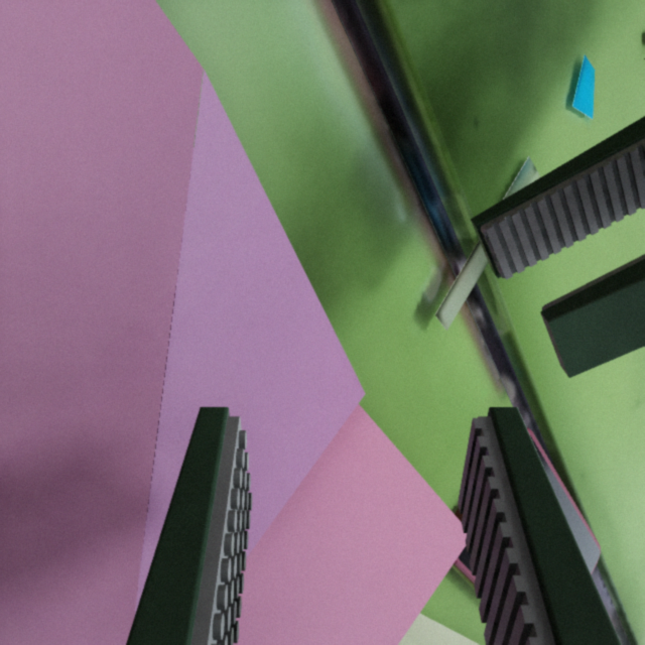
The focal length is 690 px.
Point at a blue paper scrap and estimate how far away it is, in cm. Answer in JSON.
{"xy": [586, 105], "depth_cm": 28.4}
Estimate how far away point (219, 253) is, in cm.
14.9
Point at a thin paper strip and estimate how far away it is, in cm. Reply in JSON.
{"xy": [449, 310], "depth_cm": 25.9}
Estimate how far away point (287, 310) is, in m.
0.17
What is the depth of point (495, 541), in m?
0.10
